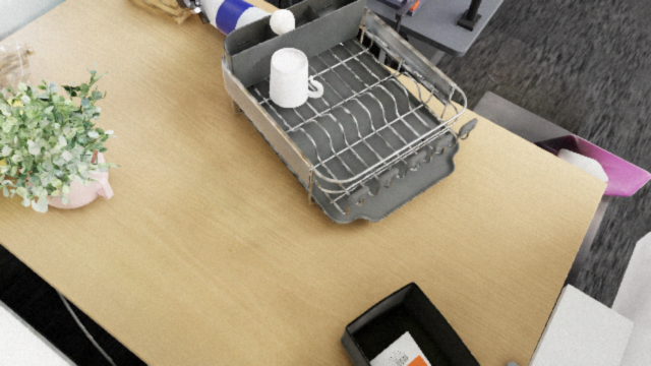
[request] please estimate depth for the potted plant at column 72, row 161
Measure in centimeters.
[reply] 74.4 cm.
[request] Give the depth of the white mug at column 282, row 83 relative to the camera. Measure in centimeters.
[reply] About 92.5 cm from the camera.
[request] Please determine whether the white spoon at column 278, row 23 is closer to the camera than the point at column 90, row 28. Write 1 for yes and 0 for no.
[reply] 1
